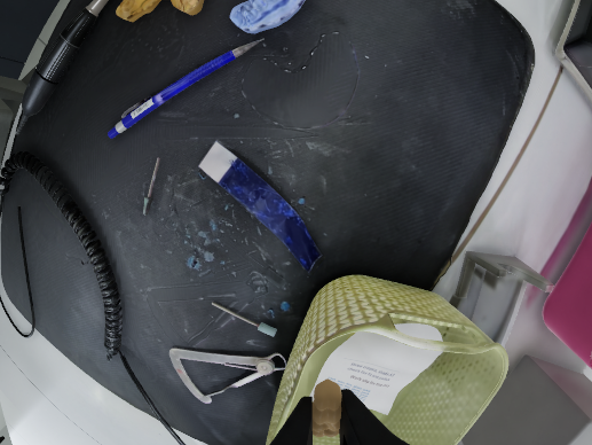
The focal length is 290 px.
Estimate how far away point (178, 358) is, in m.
0.204
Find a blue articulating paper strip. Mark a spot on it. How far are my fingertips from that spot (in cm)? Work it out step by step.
Where the fingertips would meet: at (325, 406), depth ~ 7.7 cm
Blue articulating paper strip: at (225, 170), depth ~ 17.9 cm
Forward = object depth - fingertip depth = 17.9 - 7.7 = 10.2 cm
Right of the fingertips ~ -6.1 cm
Down from the fingertips ~ -8.4 cm
Distance = sqrt(forward**2 + right**2 + down**2) = sqrt(10.2**2 + (-6.1)**2 + (-8.4)**2) = 14.6 cm
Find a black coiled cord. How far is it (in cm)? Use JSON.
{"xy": [76, 213], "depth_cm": 17.8}
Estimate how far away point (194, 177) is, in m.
0.186
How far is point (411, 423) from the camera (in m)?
0.181
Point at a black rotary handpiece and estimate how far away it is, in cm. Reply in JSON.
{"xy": [49, 73], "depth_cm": 15.4}
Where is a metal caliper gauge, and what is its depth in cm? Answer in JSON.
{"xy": [261, 368], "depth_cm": 19.8}
